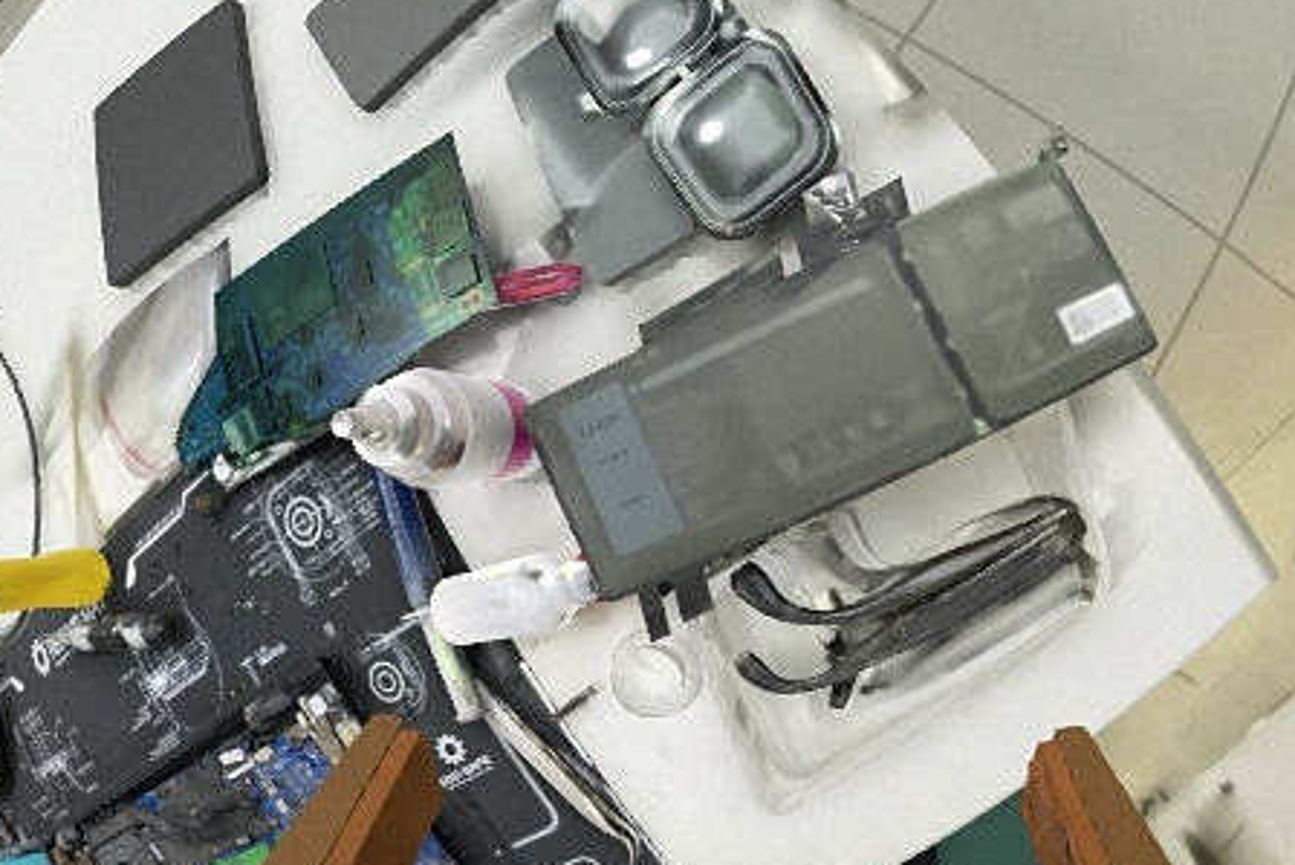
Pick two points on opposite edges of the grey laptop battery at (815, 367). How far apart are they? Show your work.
True size ≈ 20.8 cm
Edge pixels: (563, 515), (1086, 208)
Size in the image = √((1086 − 563)² + (515 − 208)²) = 606 px
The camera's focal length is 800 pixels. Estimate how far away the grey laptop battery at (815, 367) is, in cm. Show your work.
Depth = focal length × true size ÷ size in the image = 800 × 20.8 ÷ 606 = 27.5 cm
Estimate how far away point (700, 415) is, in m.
0.26
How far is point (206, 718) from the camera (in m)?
0.32
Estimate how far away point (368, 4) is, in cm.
35.2
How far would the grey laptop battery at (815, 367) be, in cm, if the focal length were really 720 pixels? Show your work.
Depth = focal length × true size ÷ size in the image = 720 × 20.8 ÷ 606 = 24.7 cm
